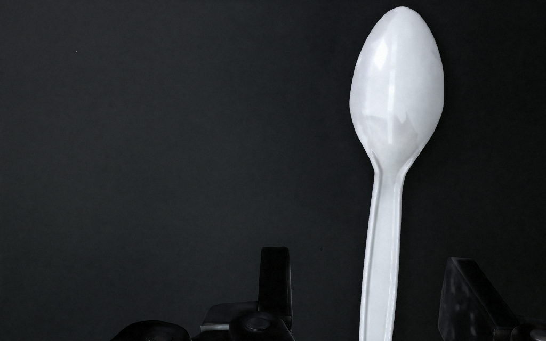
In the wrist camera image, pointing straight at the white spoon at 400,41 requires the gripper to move up.
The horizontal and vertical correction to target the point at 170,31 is 5.7 centimetres left and 6.4 centimetres up.
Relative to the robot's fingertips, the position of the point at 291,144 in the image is higher.
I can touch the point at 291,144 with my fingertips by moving 1.7 centimetres left, 2.5 centimetres up and 5.7 centimetres forward.
